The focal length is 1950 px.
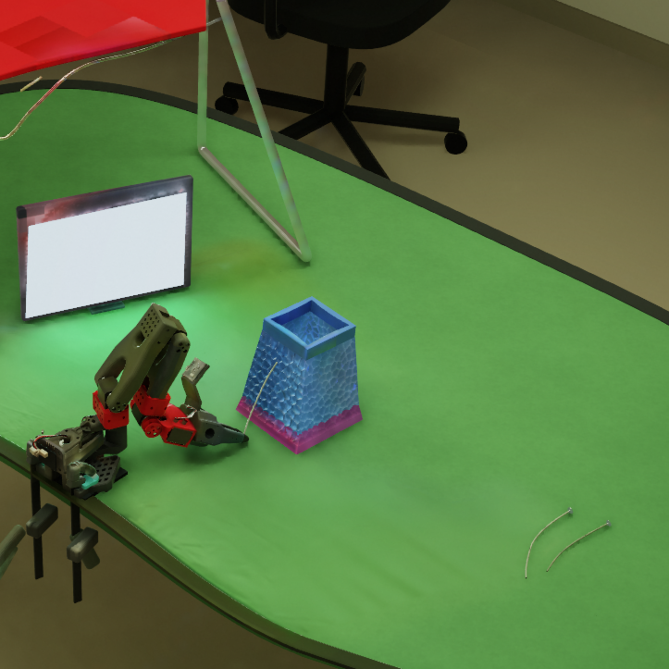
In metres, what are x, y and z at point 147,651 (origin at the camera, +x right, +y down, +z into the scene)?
(-0.325, 0.553, 3.399)

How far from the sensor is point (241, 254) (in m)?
3.086

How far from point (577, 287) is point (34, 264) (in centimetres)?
84.9

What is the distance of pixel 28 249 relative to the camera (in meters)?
2.826

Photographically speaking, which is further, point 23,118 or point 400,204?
point 400,204

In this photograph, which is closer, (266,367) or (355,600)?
(355,600)

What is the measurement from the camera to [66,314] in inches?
115.25

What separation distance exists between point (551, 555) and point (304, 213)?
877 mm

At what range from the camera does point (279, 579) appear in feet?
8.130

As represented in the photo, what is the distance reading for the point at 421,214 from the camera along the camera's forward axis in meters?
3.215

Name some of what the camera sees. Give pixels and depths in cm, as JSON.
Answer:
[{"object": "red furniture", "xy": [15, 14], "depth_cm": 272.8}, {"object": "blue basket", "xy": [327, 353], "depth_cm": 265.5}, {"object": "white light panel", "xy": [138, 230], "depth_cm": 289.4}]

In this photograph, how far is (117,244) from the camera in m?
2.891

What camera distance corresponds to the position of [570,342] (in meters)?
2.941

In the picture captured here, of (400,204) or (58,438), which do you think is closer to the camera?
(58,438)

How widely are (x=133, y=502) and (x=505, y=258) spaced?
2.772 feet

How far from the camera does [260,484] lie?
2.628 m

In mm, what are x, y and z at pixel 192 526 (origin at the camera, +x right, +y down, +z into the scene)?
(-185, 250, 2539)

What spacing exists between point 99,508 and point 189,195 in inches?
22.24
